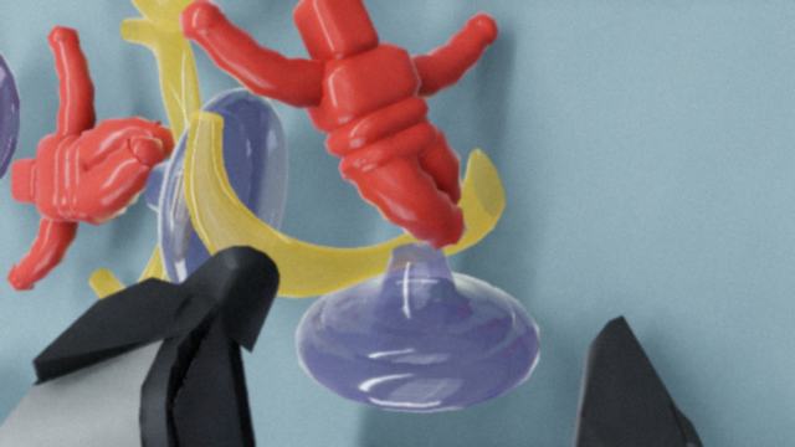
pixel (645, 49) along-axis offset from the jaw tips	3 centimetres
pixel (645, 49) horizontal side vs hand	right
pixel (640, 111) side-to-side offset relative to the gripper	3 centimetres to the right
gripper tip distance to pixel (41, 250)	8 centimetres
